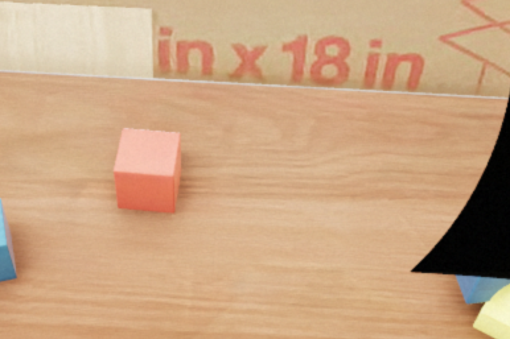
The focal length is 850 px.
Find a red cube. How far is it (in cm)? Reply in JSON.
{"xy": [139, 180], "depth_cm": 41.3}
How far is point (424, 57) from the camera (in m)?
0.50
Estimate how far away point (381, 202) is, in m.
0.44
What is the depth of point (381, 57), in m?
0.50
